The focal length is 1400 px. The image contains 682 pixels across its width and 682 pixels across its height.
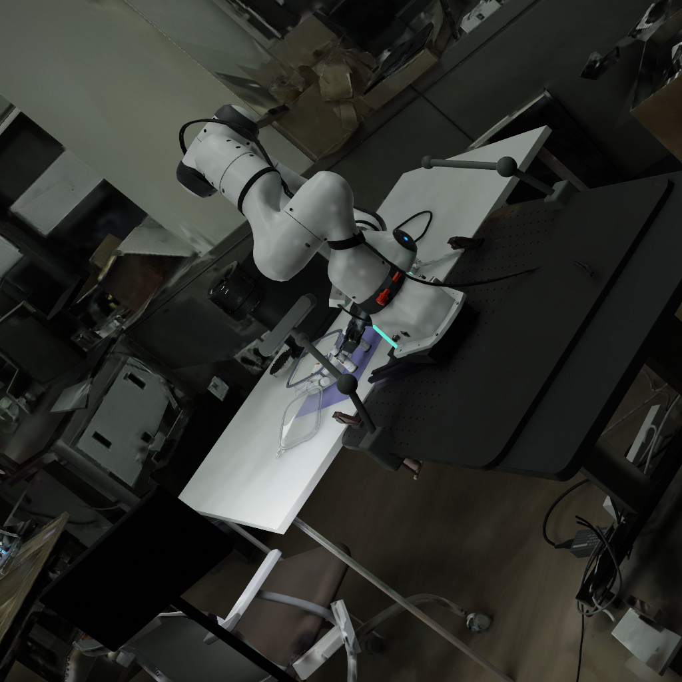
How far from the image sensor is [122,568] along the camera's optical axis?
2733mm

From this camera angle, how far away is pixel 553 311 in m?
2.642

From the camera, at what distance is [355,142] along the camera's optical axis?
15.861 ft

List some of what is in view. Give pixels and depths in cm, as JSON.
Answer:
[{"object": "clear plastic container", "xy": [307, 404], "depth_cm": 341.0}, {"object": "open carton", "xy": [325, 111], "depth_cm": 479.1}]

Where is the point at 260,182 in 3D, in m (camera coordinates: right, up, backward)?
(-0.167, 0.328, -2.893)

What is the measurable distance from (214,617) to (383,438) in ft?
2.269

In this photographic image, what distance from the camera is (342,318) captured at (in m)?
3.762

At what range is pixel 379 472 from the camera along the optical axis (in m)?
4.863

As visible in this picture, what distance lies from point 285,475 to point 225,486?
347 millimetres

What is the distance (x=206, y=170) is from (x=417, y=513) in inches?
70.94

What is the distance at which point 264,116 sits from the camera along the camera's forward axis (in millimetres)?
4790

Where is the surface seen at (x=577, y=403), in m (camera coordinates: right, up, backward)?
(0.400, -0.105, -2.375)

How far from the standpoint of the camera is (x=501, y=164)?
289.7 centimetres

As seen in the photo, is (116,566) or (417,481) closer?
(116,566)

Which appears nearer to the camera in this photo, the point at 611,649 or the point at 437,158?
the point at 611,649

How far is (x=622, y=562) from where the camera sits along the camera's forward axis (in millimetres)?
3369

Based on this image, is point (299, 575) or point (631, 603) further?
point (299, 575)

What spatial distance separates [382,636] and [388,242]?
139.5 centimetres
